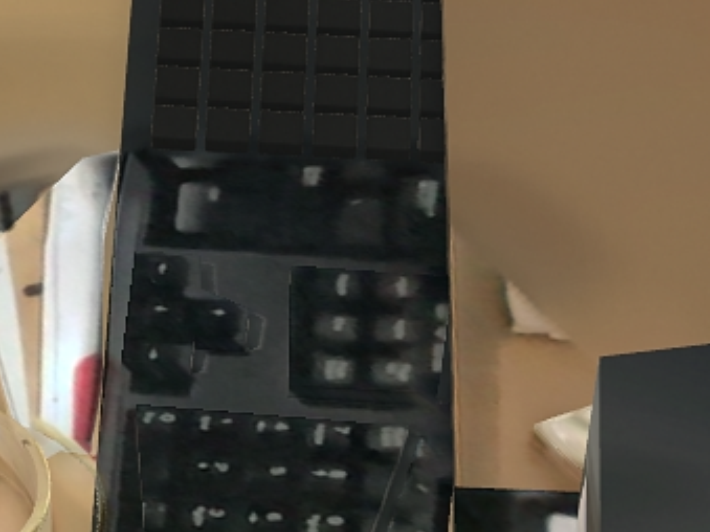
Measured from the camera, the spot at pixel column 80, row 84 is 1.57 m away.
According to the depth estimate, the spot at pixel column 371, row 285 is 1.49 m from the camera.
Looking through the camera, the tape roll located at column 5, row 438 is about 1.44 m away.
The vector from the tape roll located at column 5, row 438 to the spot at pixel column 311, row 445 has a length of 0.10 m.
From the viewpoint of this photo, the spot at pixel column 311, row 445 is 1.45 m away.
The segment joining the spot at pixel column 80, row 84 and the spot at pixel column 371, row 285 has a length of 0.15 m.
